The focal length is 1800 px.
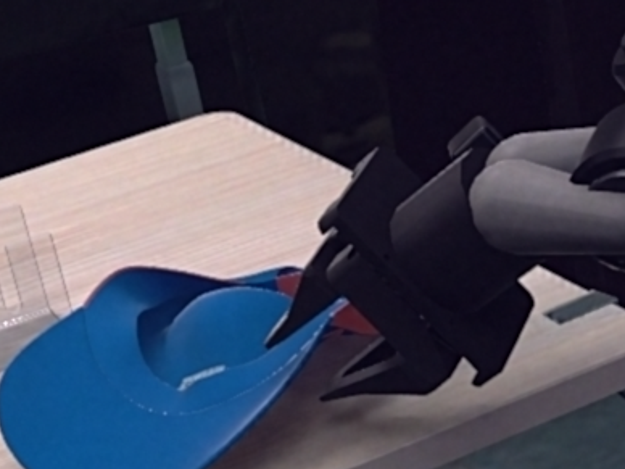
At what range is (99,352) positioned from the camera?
0.913 m

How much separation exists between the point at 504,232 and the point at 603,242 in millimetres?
44

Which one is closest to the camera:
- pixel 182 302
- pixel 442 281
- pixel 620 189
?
pixel 620 189

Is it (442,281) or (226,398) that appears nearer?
(442,281)

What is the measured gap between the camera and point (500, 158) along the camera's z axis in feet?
2.473

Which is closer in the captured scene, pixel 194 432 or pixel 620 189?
pixel 620 189

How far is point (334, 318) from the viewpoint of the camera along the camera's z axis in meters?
0.879

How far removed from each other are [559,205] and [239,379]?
0.224 meters

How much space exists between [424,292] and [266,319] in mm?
173

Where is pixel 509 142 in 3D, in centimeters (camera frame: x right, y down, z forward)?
(8.3, -3.9, 75.8)

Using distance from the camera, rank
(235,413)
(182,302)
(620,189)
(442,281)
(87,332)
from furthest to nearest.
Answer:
(182,302), (87,332), (235,413), (442,281), (620,189)

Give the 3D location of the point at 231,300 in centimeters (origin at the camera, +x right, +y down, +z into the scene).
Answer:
(-4.2, 3.4, 93.0)

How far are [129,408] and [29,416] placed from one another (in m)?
0.049

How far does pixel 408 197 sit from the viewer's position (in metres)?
0.796

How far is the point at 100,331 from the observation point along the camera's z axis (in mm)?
926

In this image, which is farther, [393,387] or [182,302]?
[182,302]

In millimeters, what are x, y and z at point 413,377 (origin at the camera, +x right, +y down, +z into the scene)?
(44, 62, 782)

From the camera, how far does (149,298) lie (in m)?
0.981

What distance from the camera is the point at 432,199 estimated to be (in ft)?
2.482

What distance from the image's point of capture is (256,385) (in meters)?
0.860

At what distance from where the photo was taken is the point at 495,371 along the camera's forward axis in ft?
2.519

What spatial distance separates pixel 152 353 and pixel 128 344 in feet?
0.161

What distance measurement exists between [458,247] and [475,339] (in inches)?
1.88
